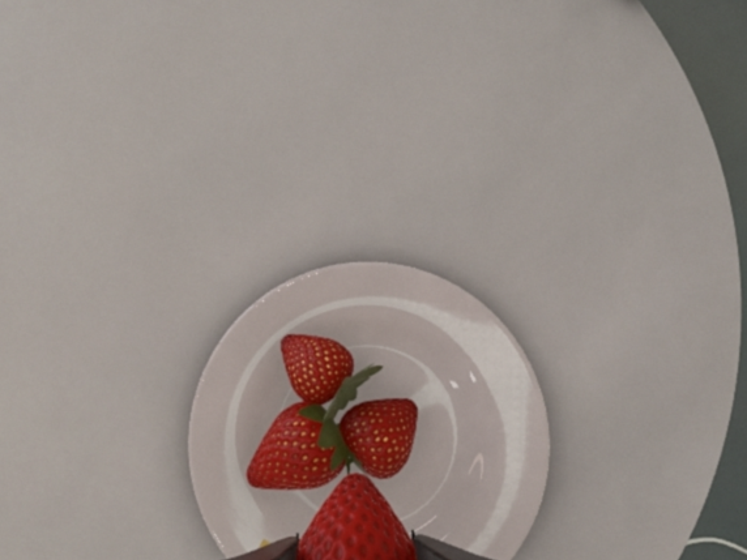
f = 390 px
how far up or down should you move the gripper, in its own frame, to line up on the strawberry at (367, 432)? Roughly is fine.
3 cm up in the tool frame.
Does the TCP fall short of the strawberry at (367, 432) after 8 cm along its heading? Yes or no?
No
